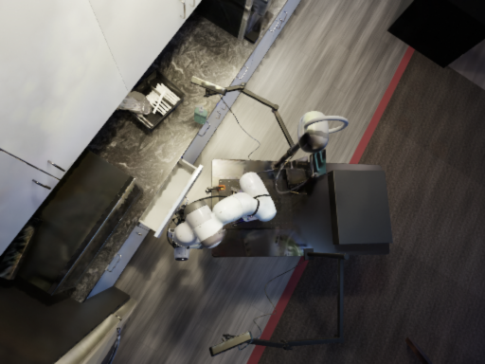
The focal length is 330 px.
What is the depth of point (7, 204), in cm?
111.5
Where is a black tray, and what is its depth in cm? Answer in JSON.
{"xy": [144, 89], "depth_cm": 195.3}
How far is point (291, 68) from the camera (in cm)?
310.3
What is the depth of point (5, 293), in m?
1.29
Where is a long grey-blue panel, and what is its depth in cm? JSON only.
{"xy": [124, 252], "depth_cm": 206.8}
